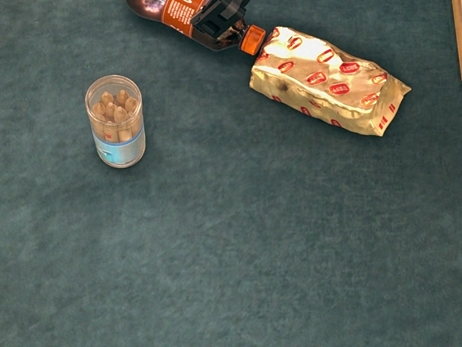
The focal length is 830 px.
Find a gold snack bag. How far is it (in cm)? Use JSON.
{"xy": [321, 80], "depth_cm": 90.7}
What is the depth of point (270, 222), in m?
0.883
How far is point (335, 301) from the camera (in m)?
0.857
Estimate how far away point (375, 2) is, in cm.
98.9
